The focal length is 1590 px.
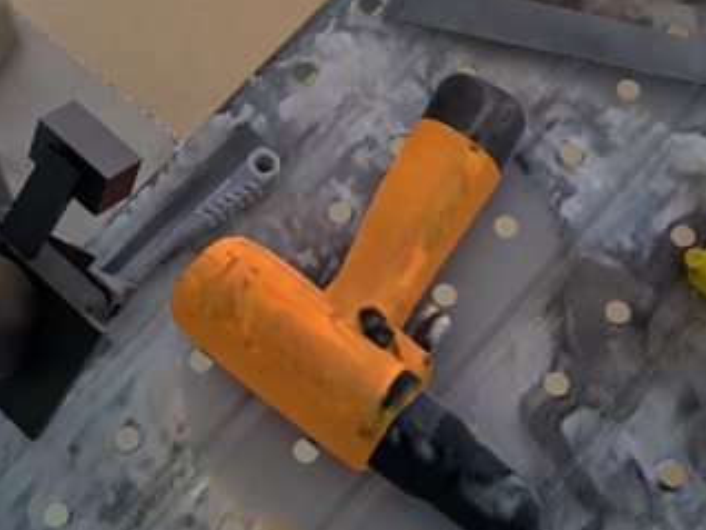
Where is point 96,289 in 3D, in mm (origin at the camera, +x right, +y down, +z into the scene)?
(-116, 11, 712)

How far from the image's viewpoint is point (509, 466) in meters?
0.75

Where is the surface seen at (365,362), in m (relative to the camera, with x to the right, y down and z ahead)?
(0.006, 0.046, 0.741)

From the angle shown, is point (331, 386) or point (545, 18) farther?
point (545, 18)

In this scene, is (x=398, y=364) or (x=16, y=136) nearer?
(x=398, y=364)

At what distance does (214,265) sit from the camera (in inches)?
29.59

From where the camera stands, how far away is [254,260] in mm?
757

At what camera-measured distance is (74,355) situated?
0.69 m

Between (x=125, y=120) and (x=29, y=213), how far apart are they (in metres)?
1.25

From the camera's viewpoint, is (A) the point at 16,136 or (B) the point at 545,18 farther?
(A) the point at 16,136

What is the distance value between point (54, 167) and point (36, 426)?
12.2 centimetres

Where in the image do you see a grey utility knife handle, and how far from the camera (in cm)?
(229, 198), 81.6 cm

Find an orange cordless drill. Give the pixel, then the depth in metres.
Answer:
(367, 353), 0.745 metres

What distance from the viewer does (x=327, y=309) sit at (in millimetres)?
753

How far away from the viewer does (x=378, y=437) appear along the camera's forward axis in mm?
735

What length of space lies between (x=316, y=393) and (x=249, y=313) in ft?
0.16

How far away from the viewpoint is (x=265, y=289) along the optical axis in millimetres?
749

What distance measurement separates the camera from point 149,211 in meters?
0.81

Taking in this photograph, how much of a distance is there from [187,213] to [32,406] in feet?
0.50
